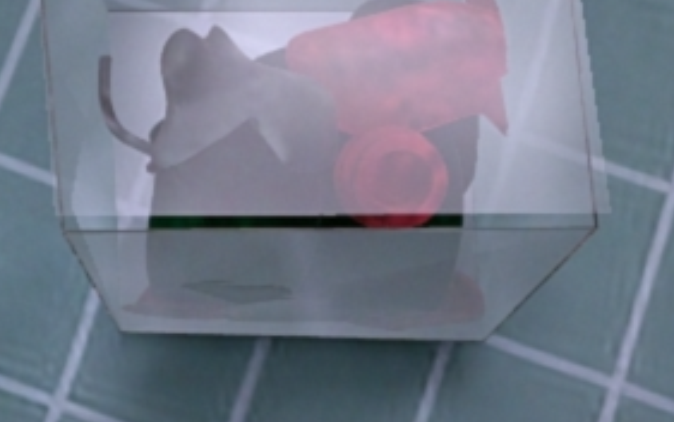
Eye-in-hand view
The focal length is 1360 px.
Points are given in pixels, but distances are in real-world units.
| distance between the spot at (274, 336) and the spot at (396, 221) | 7.1 centimetres |
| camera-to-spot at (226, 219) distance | 23.6 centimetres |
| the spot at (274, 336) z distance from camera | 30.2 centimetres |
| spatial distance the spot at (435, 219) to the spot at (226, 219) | 5.3 centimetres |
